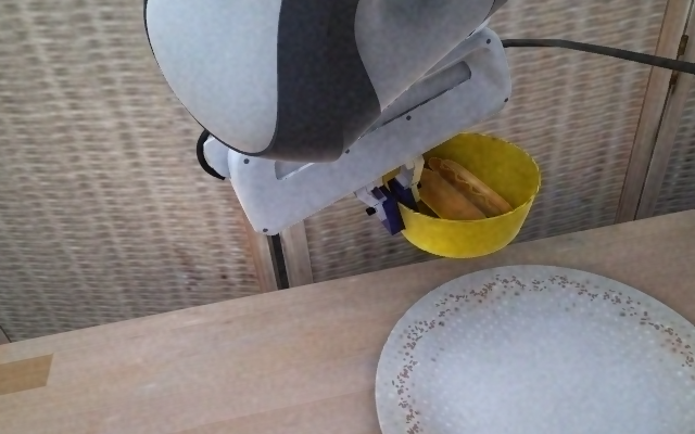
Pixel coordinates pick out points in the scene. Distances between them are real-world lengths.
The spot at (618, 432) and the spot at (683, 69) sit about 25.2 cm from each other.
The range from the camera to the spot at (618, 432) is 43.6 cm.
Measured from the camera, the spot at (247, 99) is 19.6 cm away.
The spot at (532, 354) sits 49.3 cm from the camera.
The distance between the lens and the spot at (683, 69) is 35.4 cm.
